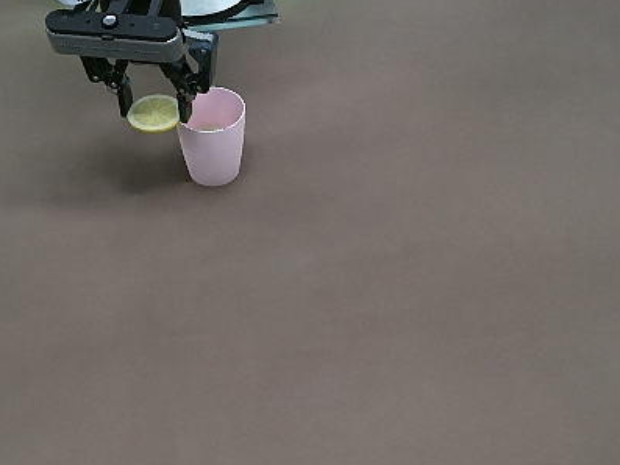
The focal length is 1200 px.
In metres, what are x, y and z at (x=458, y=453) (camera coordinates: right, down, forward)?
(0.130, 0.194, 1.051)

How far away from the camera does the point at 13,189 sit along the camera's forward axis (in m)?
1.293

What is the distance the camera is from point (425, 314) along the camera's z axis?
116.6 cm

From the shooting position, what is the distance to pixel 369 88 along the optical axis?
1.417m

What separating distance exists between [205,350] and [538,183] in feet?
1.366

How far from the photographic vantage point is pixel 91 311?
1168 mm

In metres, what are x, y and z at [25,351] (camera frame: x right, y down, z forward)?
(-0.271, 0.114, 1.132)

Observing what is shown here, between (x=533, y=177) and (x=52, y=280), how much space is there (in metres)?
0.524

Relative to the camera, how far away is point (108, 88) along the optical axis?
1.193m

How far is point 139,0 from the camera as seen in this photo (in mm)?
1076

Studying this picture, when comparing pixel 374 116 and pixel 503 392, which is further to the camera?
pixel 374 116

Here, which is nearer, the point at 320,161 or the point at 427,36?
the point at 320,161

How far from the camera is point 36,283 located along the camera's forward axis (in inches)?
47.04

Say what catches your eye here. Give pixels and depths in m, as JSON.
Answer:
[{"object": "yellow lemon slice", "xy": [156, 117], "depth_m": 1.207}, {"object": "pink cup", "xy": [217, 161], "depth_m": 1.260}]

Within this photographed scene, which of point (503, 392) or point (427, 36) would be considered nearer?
point (503, 392)

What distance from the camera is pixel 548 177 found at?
4.285ft

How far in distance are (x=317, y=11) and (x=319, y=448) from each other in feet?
2.193

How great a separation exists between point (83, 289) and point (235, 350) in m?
0.174
